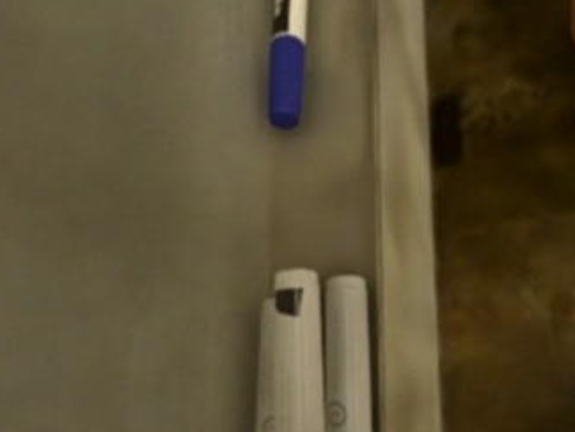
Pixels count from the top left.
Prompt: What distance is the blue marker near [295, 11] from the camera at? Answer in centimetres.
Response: 21.7

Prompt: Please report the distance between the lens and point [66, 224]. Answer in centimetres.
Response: 10.7

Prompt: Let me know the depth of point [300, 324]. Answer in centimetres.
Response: 13.1

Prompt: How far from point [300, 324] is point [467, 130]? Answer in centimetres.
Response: 100.0

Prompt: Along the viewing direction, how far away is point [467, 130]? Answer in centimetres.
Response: 101.2

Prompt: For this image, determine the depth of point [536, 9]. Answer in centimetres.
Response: 104.2

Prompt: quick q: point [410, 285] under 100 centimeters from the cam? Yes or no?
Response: yes

